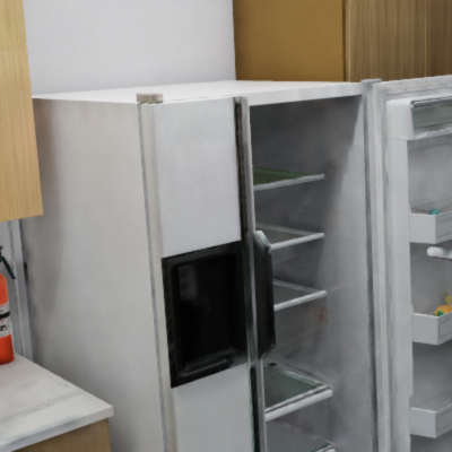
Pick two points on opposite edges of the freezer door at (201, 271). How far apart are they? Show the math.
Actual span ~ 33.3 cm
Endpoints: (153, 276), (272, 265)
Apparent span = sqrt((272 - 153)**2 + (276 - 265)**2) = 120 px
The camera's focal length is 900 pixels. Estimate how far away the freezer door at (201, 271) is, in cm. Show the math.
Distance from the camera = focal length * actual span / apparent span = 900 * 33.3 / 120 = 249.7 cm
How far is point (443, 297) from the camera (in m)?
3.189
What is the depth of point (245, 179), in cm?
248.9
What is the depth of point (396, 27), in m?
3.087
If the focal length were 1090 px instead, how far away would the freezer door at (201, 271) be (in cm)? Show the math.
Distance from the camera = focal length * actual span / apparent span = 1090 * 33.3 / 120 = 302.5 cm
